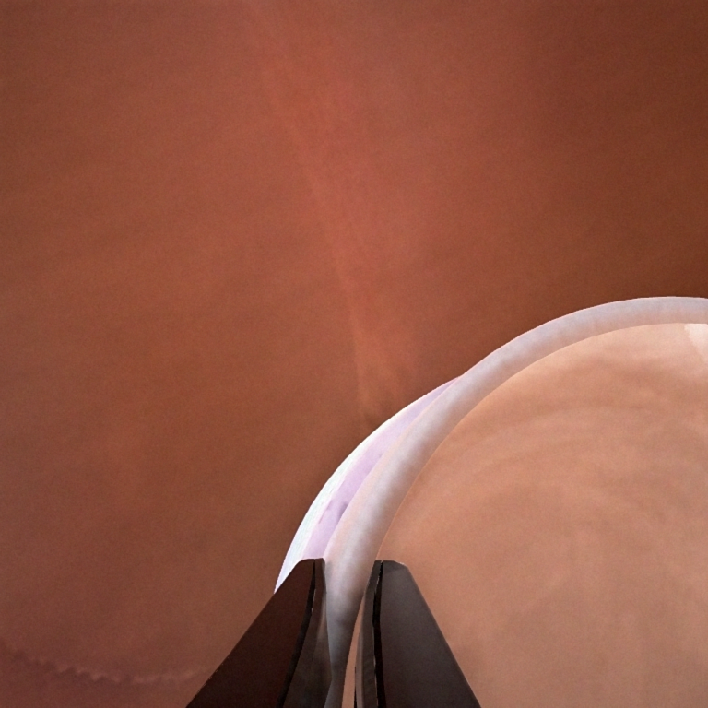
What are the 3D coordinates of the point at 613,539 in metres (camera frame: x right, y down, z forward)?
(0.050, 0.036, 0.137)

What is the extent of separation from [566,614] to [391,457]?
0.067 m

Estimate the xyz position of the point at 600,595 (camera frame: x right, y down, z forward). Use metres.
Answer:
(0.046, 0.045, 0.134)

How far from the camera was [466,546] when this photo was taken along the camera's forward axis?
0.425ft

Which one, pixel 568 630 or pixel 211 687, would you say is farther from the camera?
pixel 568 630

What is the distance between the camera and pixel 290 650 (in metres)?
0.065

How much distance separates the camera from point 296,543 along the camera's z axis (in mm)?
119

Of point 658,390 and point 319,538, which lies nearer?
point 319,538

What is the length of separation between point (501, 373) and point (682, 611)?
0.077 metres

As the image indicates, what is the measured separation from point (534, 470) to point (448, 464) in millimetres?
19

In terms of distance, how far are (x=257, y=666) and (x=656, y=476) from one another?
102 mm

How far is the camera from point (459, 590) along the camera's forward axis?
127mm

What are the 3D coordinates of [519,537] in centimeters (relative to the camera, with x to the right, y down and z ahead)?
(3.1, 3.4, 13.3)

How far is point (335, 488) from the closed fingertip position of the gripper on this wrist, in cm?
2.6

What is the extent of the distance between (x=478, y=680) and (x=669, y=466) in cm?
5.4

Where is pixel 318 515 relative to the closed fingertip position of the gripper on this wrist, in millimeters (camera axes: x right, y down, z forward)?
(-4, -6, 22)

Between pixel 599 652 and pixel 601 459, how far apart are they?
0.115ft

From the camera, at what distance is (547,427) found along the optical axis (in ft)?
0.436

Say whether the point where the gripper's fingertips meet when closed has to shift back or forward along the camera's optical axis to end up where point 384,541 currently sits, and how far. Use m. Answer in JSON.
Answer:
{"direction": "forward", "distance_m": 0.031}

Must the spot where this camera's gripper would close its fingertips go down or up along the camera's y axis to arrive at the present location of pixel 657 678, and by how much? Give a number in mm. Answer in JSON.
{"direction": "down", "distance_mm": 28}

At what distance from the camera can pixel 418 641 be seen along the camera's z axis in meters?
0.068

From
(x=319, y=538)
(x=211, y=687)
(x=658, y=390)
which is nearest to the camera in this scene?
(x=211, y=687)

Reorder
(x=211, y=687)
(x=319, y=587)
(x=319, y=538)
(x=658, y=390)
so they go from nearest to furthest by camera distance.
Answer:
(x=211, y=687) < (x=319, y=587) < (x=319, y=538) < (x=658, y=390)

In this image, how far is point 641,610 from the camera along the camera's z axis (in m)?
0.134

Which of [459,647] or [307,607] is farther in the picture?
[459,647]

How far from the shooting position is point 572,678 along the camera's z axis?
5.03 inches

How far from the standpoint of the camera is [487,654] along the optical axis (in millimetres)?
126
